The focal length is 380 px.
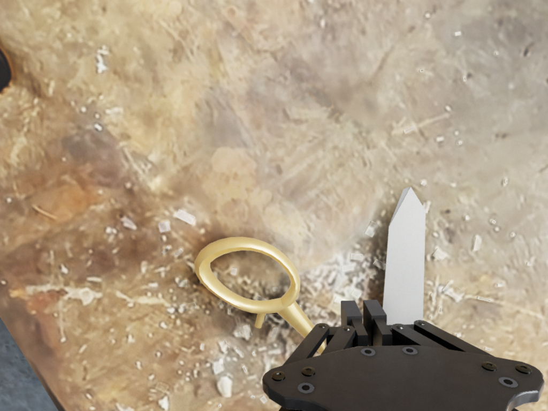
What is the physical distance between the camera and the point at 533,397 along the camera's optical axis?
4.55 inches

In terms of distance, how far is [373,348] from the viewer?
14.1cm

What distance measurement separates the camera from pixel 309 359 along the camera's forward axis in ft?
0.444

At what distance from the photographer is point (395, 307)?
203 millimetres

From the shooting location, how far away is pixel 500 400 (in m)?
0.112

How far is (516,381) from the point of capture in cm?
12.0

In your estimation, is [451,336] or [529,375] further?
[451,336]

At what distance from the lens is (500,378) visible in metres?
0.122

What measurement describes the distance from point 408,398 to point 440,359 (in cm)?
2.6

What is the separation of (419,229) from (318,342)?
8.3cm

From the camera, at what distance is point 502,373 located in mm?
124

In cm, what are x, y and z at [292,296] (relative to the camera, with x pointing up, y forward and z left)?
(-4.7, 19.9, -1.0)

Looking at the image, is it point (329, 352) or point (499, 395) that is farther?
point (329, 352)

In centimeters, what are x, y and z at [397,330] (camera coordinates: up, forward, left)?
(-5.2, 15.8, -5.1)

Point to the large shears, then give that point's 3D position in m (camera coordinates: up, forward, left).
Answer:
(408, 263), at (-0.030, 0.198, -0.069)

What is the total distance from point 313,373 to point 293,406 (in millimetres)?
14

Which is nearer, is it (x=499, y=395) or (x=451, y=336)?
(x=499, y=395)
